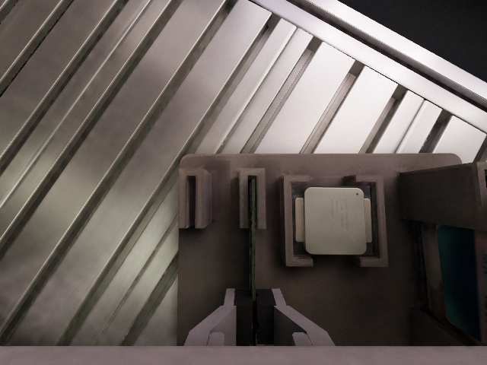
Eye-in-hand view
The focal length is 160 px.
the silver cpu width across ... 5.1 centimetres
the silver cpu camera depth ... 10.3 centimetres
